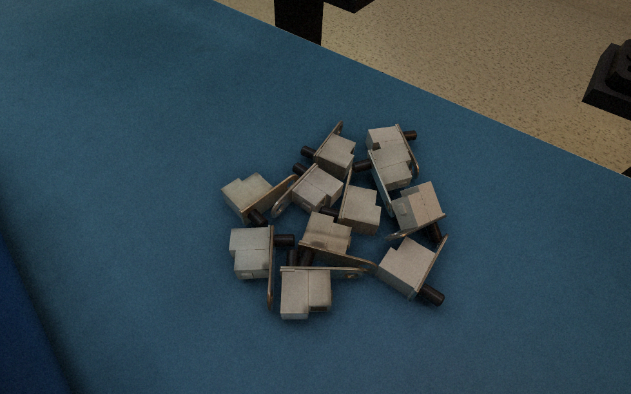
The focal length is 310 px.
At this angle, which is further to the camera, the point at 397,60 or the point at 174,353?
the point at 397,60

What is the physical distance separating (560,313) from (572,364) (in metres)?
0.02

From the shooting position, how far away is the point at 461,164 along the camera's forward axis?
19.3cm

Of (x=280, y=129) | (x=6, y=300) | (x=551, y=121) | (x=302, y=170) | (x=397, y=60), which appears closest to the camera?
(x=6, y=300)

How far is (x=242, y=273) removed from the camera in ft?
0.46

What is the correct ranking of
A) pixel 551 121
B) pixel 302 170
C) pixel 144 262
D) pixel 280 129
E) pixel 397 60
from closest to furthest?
1. pixel 144 262
2. pixel 302 170
3. pixel 280 129
4. pixel 551 121
5. pixel 397 60

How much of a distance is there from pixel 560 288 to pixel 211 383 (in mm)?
163

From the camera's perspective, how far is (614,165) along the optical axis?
1.31 m

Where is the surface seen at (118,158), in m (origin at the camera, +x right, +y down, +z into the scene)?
(-0.118, -0.023, 0.185)

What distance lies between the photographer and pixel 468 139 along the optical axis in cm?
20.6

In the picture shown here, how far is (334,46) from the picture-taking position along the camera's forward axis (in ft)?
5.73

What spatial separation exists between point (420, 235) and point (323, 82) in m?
0.14

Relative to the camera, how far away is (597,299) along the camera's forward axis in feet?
0.49

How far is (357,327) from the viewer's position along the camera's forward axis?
0.14 m

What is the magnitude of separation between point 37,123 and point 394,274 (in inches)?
9.25

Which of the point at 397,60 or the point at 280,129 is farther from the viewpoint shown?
the point at 397,60

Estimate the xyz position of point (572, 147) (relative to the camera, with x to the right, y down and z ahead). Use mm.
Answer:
(1106, -212, 1360)

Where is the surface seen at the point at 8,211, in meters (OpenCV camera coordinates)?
(-0.160, 0.008, 0.161)

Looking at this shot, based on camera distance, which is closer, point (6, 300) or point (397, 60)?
point (6, 300)

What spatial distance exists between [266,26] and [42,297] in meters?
0.25

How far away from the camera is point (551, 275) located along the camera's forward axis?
6.07 inches

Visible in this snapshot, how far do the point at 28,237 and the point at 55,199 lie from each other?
23 mm

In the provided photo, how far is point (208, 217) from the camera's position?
0.16m
